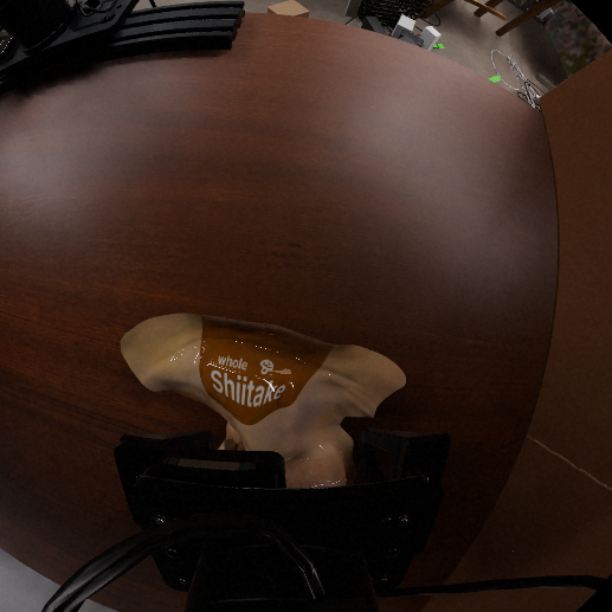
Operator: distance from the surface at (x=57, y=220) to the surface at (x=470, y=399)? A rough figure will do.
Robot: ~39 centimetres.
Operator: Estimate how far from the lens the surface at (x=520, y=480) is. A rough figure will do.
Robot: ~22 centimetres.
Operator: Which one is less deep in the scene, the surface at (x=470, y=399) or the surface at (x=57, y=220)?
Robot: The surface at (x=57, y=220).
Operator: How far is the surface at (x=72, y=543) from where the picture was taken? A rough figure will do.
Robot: ~18 centimetres.
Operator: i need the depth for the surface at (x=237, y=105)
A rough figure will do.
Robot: ~18 centimetres.
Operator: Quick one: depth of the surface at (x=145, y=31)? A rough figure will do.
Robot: ~15 centimetres.
